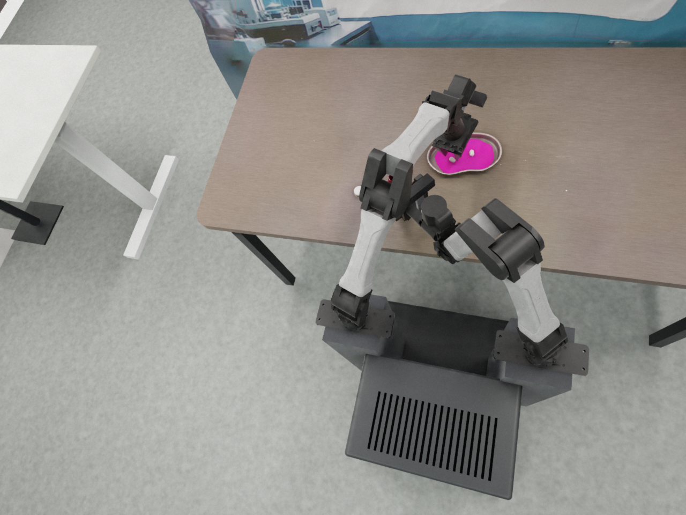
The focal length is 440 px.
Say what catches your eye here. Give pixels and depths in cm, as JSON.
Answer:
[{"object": "kidney shaped tray", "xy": [431, 154], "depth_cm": 126.2}]

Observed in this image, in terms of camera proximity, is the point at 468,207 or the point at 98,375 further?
the point at 98,375

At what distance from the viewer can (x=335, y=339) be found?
1128mm

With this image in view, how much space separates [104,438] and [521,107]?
2089 millimetres

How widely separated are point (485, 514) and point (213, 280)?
4.861 ft

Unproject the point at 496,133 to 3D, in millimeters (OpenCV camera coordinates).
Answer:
(432, -349, 1248)

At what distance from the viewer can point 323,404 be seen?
1.799 m

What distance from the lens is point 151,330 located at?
2.089 metres

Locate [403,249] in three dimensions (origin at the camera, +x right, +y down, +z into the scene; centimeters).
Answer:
(16.2, -2.2, 117.8)

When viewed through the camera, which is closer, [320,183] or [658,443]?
[320,183]

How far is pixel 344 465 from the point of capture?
5.573ft

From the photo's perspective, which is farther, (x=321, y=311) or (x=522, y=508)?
(x=522, y=508)

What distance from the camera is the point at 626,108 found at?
1193mm

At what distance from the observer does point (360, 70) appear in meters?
1.438

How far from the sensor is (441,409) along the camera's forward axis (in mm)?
1097

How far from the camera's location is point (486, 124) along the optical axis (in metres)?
1.265

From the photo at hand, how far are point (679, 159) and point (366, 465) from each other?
4.603 ft

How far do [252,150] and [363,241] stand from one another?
2.100ft
